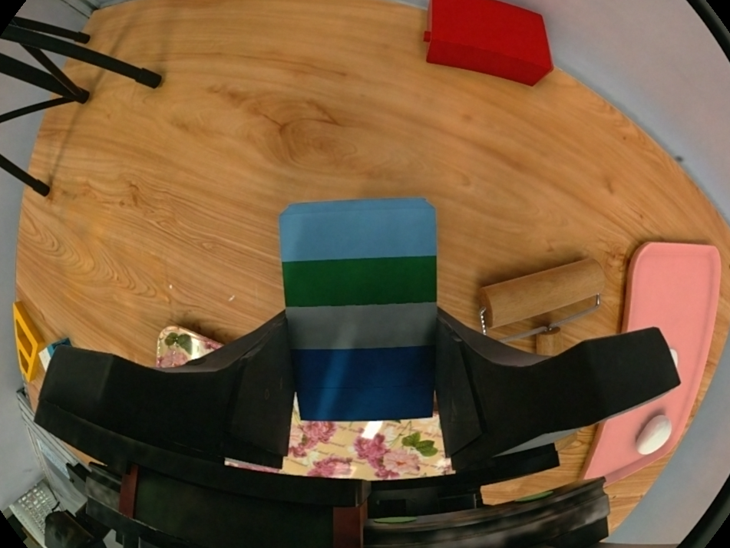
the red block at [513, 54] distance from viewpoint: 16.4 centimeters
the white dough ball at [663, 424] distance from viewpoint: 20.2 centimeters
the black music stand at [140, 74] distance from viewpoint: 17.8 centimeters
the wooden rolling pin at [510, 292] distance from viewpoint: 19.2 centimeters
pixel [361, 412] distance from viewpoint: 13.0 centimeters
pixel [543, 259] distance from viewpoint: 21.5 centimeters
